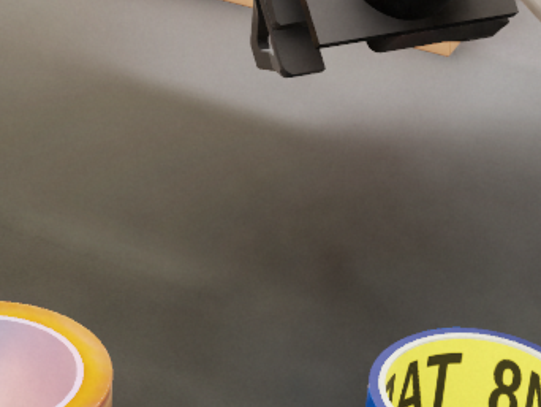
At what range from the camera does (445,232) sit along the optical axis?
98.4cm

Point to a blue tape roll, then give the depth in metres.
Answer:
[535,390], 0.816 metres

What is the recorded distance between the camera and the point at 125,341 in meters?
0.883

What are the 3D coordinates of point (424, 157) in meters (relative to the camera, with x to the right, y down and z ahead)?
(0.083, -0.025, 1.050)

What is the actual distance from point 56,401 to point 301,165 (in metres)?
0.270

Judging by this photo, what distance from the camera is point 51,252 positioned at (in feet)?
3.092

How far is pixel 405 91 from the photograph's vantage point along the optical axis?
3.661ft

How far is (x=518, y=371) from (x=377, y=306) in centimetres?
11.8

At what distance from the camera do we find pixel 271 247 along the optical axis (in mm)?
960

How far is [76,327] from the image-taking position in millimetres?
795

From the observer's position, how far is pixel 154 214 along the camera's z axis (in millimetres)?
979

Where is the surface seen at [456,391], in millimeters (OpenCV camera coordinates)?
(79, 80, 832)

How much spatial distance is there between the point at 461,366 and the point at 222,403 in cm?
10.5

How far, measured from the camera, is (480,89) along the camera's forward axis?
112.5 centimetres
